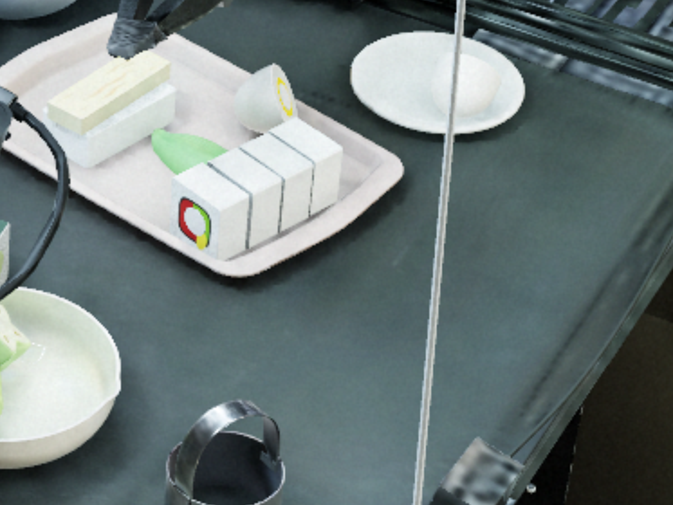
The z-distance from the camera to the pink tray @ <374, 170> is 5 ft.
The scene depth at the small grey biscuit cutter @ <255, 460> is 5 ft.
As far as I can tell, the white sushi slice @ <246, 179> is 5 ft from the camera.
As far as I can tell, the yellow block @ <132, 83> is 5 ft from the camera.
